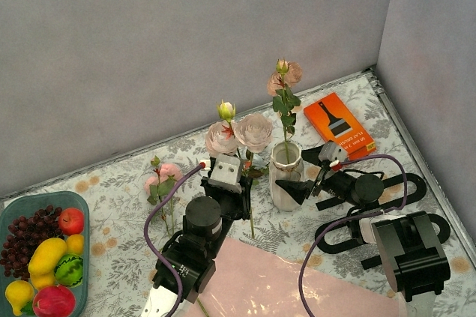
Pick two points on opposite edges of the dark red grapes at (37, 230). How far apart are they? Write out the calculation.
True size ≈ 20.8 cm
Endpoints: (5, 269), (58, 206)
Size in the image = √((58 - 5)² + (269 - 206)²) = 82 px
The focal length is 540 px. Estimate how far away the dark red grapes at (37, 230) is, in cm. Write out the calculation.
Depth = focal length × true size / size in the image = 540 × 20.8 / 82 = 137.0 cm
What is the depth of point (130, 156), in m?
1.574
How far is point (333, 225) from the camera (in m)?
1.026
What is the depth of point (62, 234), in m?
1.457
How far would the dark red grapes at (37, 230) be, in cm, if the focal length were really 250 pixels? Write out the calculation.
Depth = focal length × true size / size in the image = 250 × 20.8 / 82 = 63.4 cm
